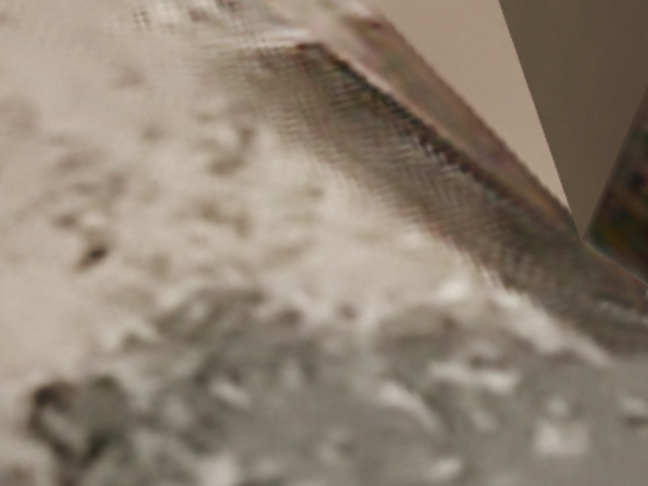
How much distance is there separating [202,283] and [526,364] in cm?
4.1

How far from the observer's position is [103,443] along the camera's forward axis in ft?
0.49

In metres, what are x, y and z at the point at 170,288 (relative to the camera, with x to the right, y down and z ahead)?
(-0.019, 0.006, 0.162)

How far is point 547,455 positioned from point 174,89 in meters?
0.07

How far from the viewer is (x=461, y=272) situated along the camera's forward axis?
0.17m

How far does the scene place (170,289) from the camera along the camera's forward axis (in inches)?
6.39

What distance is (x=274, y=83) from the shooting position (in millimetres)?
181

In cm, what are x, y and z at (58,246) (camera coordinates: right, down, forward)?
(-3.3, 0.0, 16.5)

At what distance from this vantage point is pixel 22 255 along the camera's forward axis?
0.16 metres

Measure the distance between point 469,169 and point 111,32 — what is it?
2.08 inches

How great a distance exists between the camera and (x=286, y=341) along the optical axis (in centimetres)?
15.9

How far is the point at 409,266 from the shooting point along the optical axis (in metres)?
0.17

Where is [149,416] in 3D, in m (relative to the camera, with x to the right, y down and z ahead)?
(-0.020, 0.020, 0.152)

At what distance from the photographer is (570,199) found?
0.565 ft

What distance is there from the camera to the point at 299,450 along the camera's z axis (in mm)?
151

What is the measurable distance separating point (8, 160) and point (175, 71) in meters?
0.03
